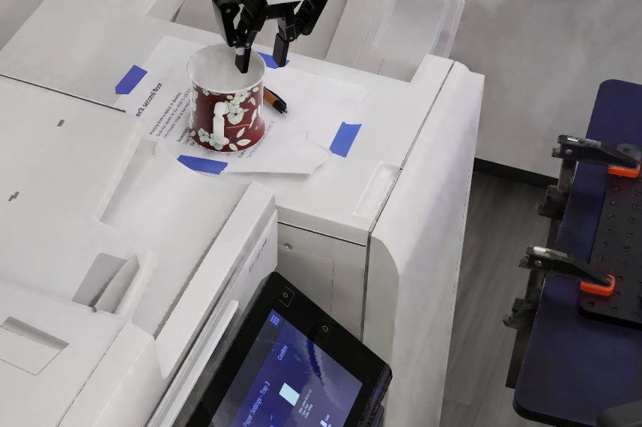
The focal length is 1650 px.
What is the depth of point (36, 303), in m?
1.570
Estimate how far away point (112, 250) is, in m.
1.658
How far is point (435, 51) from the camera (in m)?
2.335
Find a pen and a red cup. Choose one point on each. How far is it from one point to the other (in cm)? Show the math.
Pen: pixel (277, 102), depth ≈ 200.6 cm
Red cup: pixel (240, 127), depth ≈ 193.3 cm
Offset across the image ≈ 5.3 cm
Depth offset = 200.6 − 193.3 = 7.3 cm
Distance = √(offset across the image² + depth offset²) = √(5.3² + 7.3²) = 9.0 cm
